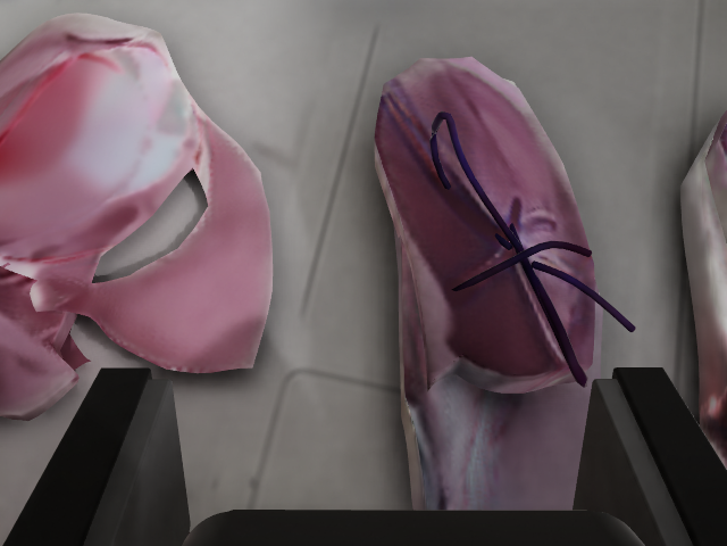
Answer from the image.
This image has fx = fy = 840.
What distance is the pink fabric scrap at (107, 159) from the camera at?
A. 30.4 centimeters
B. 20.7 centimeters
B

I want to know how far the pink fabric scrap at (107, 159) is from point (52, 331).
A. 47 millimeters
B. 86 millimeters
A

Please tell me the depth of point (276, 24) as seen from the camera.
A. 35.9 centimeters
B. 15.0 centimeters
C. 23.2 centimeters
C

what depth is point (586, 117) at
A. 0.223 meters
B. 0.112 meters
A

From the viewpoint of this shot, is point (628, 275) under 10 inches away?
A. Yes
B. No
A

